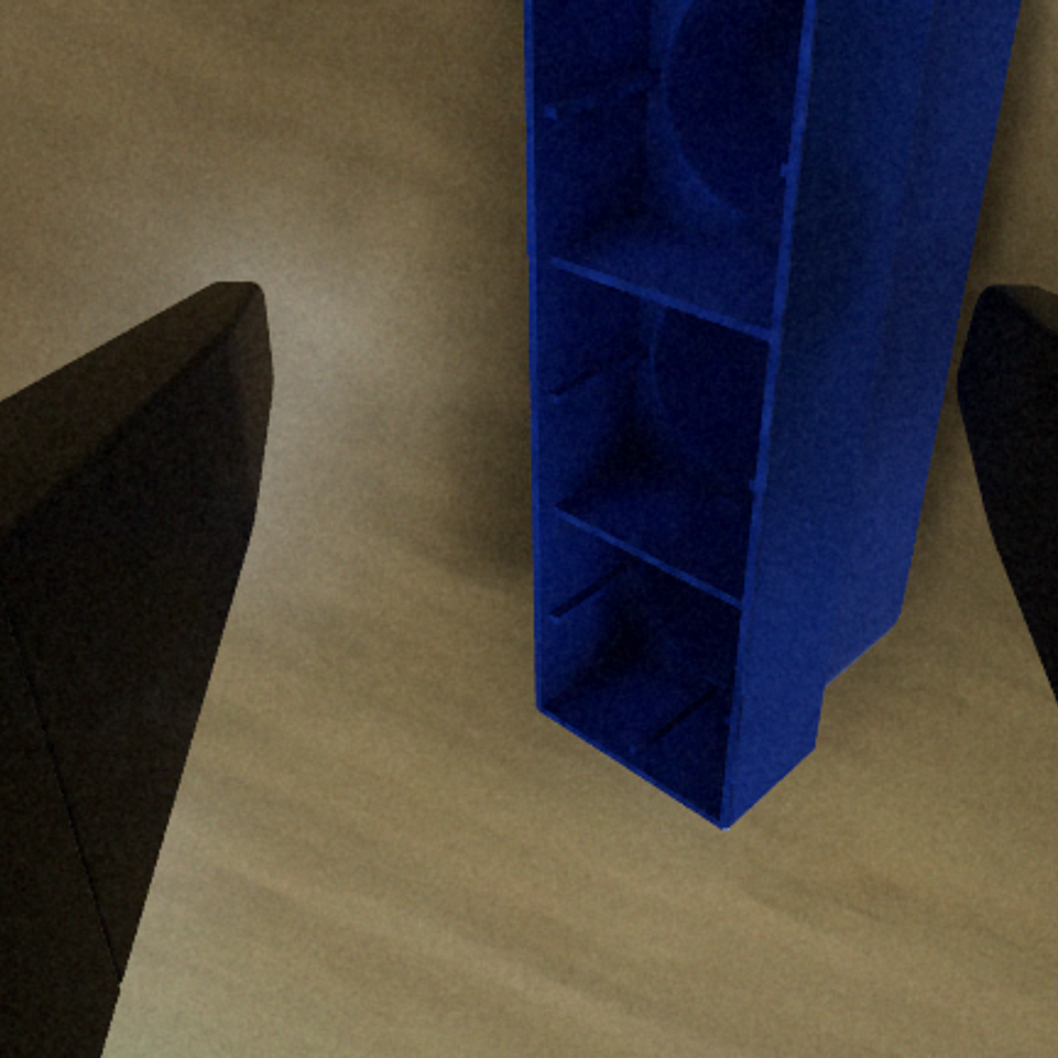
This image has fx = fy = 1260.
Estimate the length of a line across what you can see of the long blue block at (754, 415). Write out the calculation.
Physical size ≈ 4.8 cm
Endpoints: (531, 415), (940, 415)
Size in the image = 940 − 531 = 409 px
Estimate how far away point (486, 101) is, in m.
0.148
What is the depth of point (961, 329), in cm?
15.6
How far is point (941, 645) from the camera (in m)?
0.184
